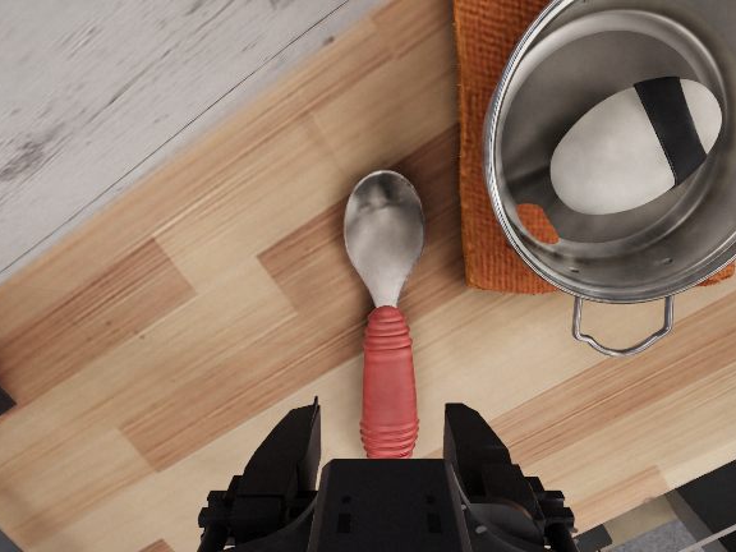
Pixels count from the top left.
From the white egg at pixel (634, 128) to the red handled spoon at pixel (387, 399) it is 5.1 inches.
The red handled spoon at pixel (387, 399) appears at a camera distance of 7.4 inches.
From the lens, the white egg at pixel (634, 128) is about 5.1 inches away.
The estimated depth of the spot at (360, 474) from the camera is 3.6 inches.
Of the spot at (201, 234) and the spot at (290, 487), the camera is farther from the spot at (201, 234).
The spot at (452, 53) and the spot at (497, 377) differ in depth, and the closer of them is the spot at (452, 53).
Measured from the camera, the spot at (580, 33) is 6.2 inches away.
